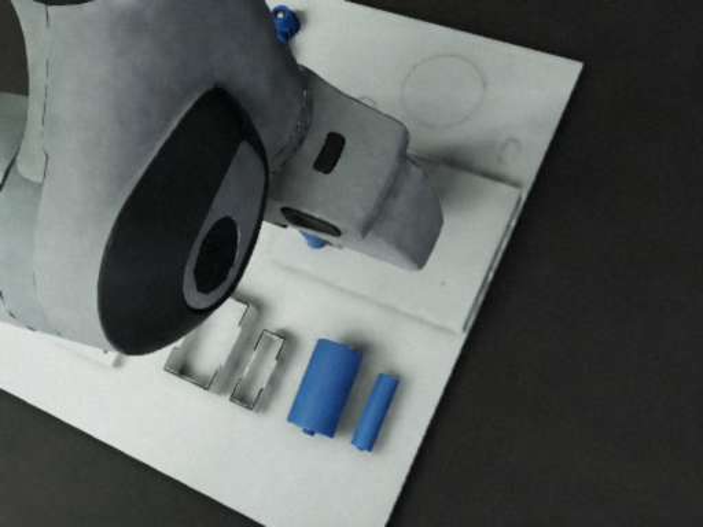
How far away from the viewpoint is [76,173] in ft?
0.975

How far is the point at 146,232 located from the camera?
0.300 meters

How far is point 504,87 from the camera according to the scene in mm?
611

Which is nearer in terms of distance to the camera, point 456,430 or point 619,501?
point 619,501

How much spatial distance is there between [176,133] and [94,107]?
0.101ft

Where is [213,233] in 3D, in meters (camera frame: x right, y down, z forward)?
(-0.053, -0.011, 0.324)

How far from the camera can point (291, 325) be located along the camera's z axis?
588 millimetres

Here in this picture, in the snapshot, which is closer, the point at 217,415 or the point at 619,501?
the point at 619,501

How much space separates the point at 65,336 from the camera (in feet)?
1.083

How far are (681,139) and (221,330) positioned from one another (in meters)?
0.347

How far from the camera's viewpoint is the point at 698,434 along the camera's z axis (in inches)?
20.12

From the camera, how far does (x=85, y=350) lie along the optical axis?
24.00 inches

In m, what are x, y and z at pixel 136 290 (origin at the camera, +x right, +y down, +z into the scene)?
(-0.078, 0.010, 0.304)

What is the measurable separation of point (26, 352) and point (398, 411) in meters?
0.289

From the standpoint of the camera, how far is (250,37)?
34.0 centimetres

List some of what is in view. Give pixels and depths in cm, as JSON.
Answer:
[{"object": "large blue cylinder", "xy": [334, 362], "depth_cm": 53.8}, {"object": "small blue cylinder", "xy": [378, 397], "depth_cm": 54.2}, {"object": "small blue gear", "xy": [287, 28], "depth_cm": 66.0}]

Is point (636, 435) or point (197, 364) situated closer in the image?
point (636, 435)

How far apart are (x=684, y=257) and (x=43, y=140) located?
413 millimetres
